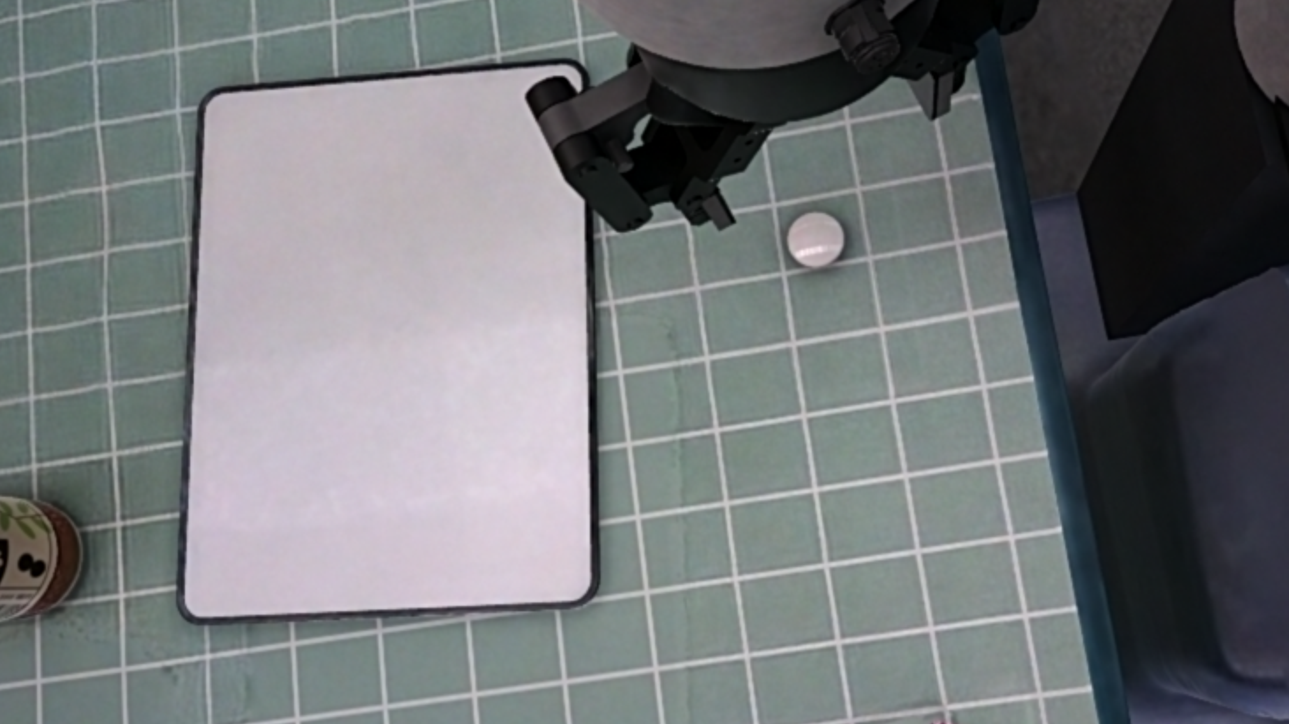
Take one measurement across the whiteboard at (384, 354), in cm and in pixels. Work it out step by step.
True span: about 30.0 cm
Endpoints: (379, 72), (389, 617)
Span in pixels = sqrt((389 - 379)^2 + (617 - 72)^2) = 545 px
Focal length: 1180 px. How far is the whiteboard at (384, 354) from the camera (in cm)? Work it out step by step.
Depth = focal length * true span / span in pixels = 1180 * 30.0 / 545 = 65.0 cm
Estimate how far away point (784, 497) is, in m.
0.61
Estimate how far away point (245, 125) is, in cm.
66.1
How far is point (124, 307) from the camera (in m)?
0.65
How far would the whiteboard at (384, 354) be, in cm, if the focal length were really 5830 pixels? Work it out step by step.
Depth = focal length * true span / span in pixels = 5830 * 30.0 / 545 = 320.9 cm
